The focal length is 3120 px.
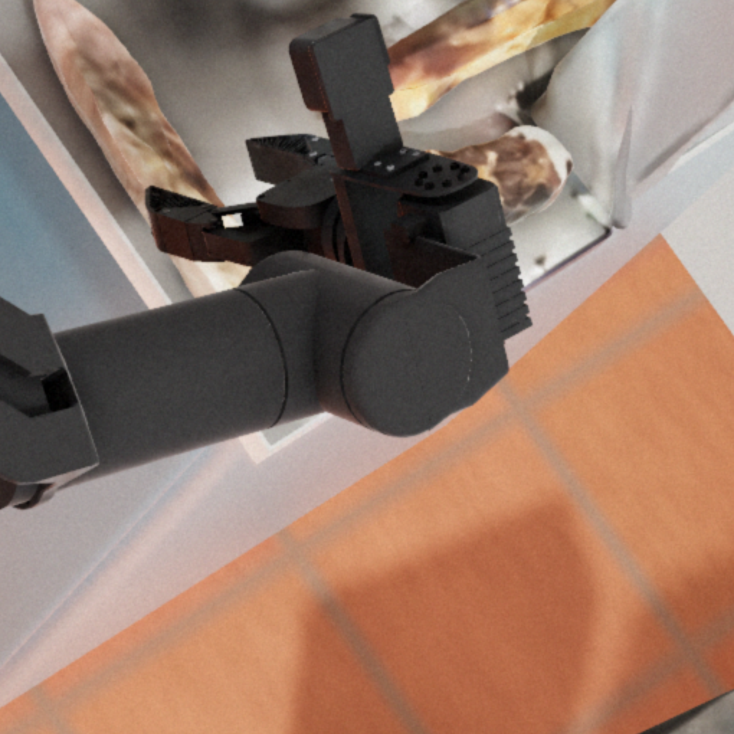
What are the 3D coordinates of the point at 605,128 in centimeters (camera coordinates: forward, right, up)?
(197.9, 15.1, 15.1)

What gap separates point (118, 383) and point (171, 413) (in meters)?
0.034

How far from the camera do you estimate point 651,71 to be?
1.935 metres

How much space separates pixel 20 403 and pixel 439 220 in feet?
0.911

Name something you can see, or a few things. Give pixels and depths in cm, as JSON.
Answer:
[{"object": "cut rib", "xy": [121, 82], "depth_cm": 189.2}]

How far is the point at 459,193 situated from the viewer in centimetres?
163.2

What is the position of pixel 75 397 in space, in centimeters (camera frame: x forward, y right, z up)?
(145.3, -13.6, -1.4)

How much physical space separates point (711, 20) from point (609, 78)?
10.0 cm

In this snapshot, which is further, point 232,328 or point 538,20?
point 538,20

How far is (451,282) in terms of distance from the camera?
1.561 m

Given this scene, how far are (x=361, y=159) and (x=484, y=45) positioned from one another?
0.356 m

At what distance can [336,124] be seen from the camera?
1.660 metres

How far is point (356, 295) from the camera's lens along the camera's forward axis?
1.562 m

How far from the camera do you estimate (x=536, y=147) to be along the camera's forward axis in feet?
6.487

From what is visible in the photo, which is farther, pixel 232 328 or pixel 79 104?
pixel 79 104

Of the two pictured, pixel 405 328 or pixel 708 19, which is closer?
pixel 405 328

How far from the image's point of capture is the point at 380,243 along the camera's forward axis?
5.570 feet

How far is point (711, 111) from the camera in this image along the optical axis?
1.916 metres
